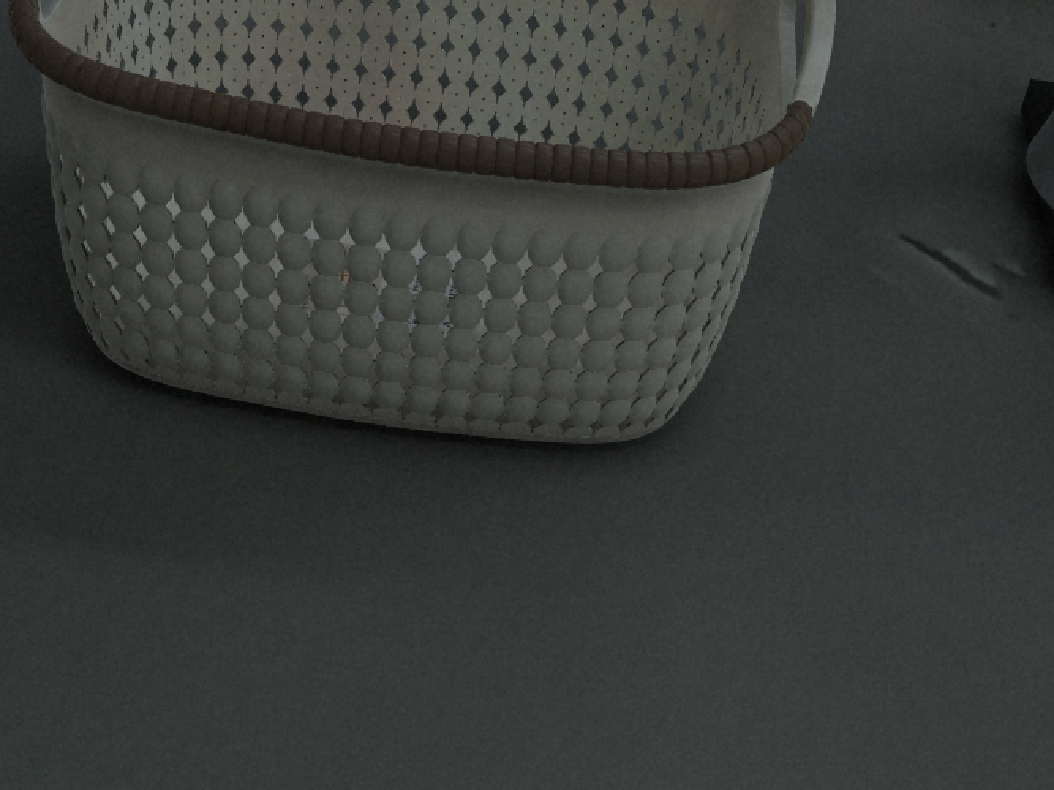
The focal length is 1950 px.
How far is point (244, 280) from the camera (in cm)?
70.1
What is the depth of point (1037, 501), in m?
0.778
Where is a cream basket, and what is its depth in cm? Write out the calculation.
Position in the image: (383, 226)
Opposite edges: (43, 78), (769, 193)
Size in pixels = sqrt((769 - 43)**2 + (193 - 78)**2) = 735 px
Actual size ~ 25.4 cm
Depth = focal length * actual size / size in pixels = 1950 * 25.4 / 735 = 67.4 cm
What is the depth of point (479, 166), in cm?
65.0
